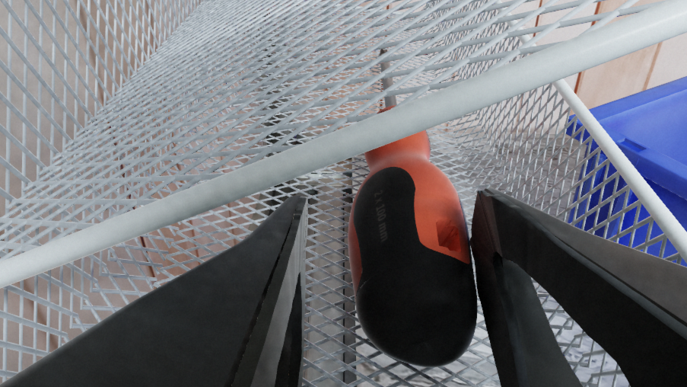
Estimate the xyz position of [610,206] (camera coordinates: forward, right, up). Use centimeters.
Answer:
(11.3, 5.9, -0.3)

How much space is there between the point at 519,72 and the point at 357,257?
78 mm

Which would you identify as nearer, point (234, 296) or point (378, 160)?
point (234, 296)

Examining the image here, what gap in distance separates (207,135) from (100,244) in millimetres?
20

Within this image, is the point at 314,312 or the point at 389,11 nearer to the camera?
the point at 389,11

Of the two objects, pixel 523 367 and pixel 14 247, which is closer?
pixel 14 247

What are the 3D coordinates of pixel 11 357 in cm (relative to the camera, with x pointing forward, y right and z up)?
(13.9, -9.1, -4.5)

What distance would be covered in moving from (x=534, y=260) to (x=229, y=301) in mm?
51

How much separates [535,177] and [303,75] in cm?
38.3

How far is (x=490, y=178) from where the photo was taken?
41.5cm

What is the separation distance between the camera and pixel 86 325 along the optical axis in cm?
11.2

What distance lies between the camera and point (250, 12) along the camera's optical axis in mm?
125

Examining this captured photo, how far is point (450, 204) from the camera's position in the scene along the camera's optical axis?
0.120m

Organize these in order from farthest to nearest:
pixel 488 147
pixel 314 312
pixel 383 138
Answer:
1. pixel 488 147
2. pixel 314 312
3. pixel 383 138

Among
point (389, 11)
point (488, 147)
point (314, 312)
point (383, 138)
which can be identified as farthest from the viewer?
point (488, 147)

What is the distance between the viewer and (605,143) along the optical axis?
0.380ft

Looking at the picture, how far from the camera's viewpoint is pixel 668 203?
243 millimetres

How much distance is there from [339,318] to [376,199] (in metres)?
0.032

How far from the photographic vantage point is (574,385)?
91mm

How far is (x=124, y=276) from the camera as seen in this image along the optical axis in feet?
0.413

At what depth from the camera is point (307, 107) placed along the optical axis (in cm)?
6.1

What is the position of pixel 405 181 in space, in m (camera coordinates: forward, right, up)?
(0.125, 0.015, 0.003)

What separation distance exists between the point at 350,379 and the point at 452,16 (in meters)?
0.271
